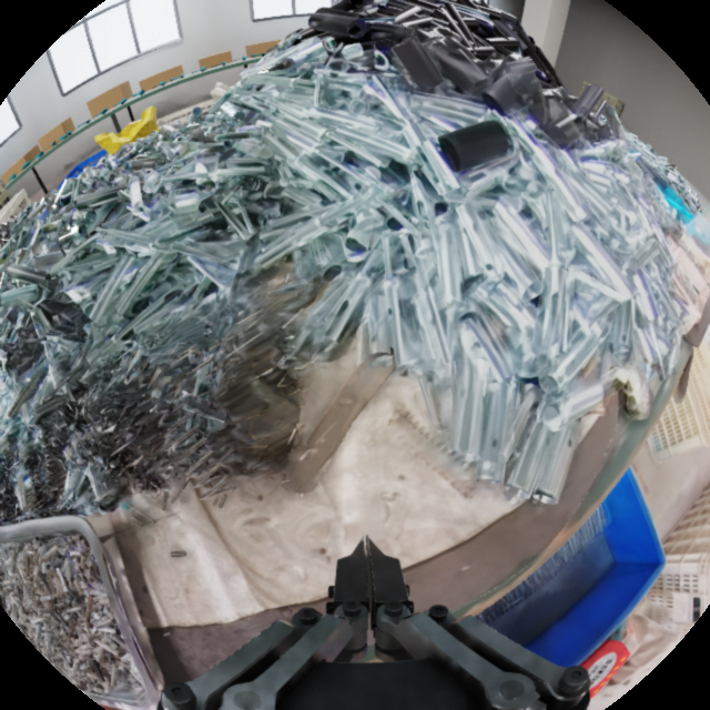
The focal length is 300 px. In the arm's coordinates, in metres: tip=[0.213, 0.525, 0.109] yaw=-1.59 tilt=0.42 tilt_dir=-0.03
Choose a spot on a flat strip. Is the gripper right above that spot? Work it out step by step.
Flat strip: at (351, 408)
Spot straight below the gripper: (362, 528)
Error right in the image ≈ -0.008 m
Error up in the image ≈ 0.085 m
Image right, in the arm's axes = (cos(yaw), sin(yaw)) = (cos(-1.59), sin(-1.59)) = (-0.019, -1.000)
Image up, in the arm's axes = (-sin(yaw), cos(yaw)) = (1.000, -0.019)
Move = error right × image right + error up × image up = -0.008 × (-0.019, -1.000) + 0.085 × (1.000, -0.019) = (0.085, 0.006) m
Goal = tip + move = (0.213, 0.525) + (0.085, 0.006) = (0.298, 0.531) m
Length of the move = √(0.085² + 0.006²) = 0.085 m
Lined up (within 0.02 m)? 0.085 ≥ 0.02, so no
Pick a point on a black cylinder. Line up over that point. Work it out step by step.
Black cylinder: at (480, 138)
Spot straight below the gripper: (362, 528)
Error right in the image ≈ 0.085 m
Error up in the image ≈ 0.238 m
Image right, in the arm's axes = (cos(yaw), sin(yaw)) = (cos(-1.59), sin(-1.59)) = (-0.019, -1.000)
Image up, in the arm's axes = (-sin(yaw), cos(yaw)) = (1.000, -0.019)
Move = error right × image right + error up × image up = 0.085 × (-0.019, -1.000) + 0.238 × (1.000, -0.019) = (0.236, -0.090) m
Goal = tip + move = (0.213, 0.525) + (0.236, -0.090) = (0.449, 0.435) m
Length of the move = √(0.236² + (-0.090)²) = 0.253 m
Already lined up (within 0.02 m)? 0.253 ≥ 0.02, so no
